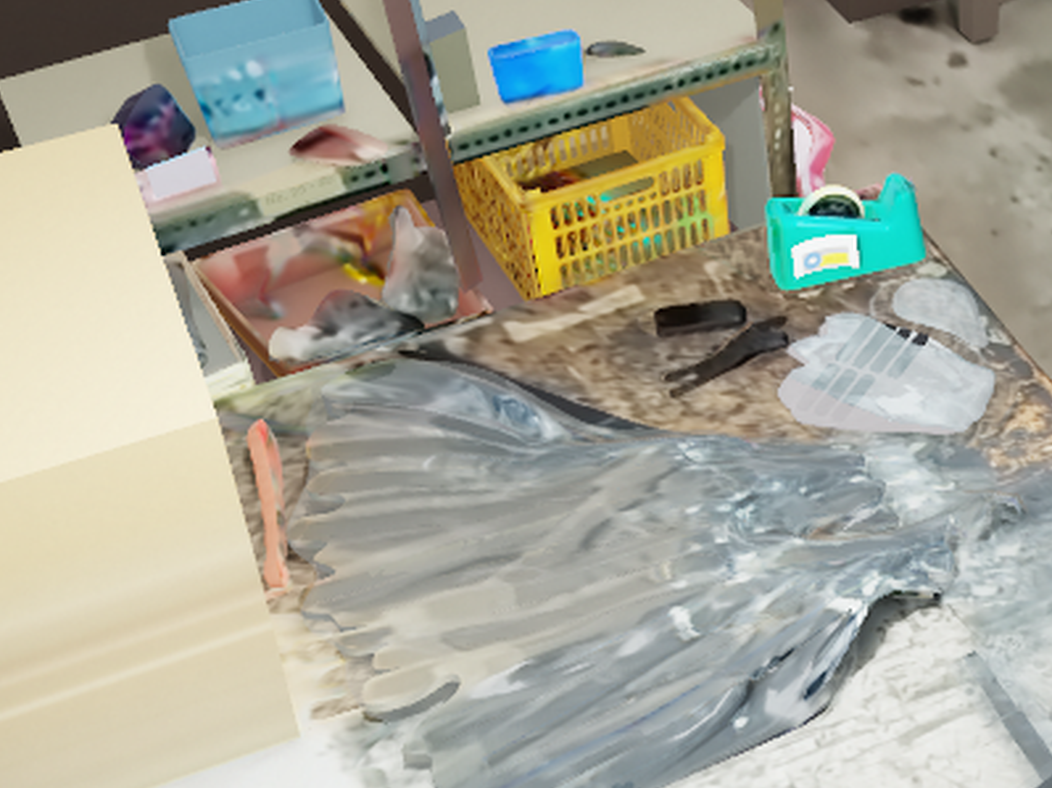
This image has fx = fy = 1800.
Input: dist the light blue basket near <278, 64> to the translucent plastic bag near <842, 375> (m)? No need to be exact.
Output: ~0.8 meters.
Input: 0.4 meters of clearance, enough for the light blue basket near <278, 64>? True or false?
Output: True.
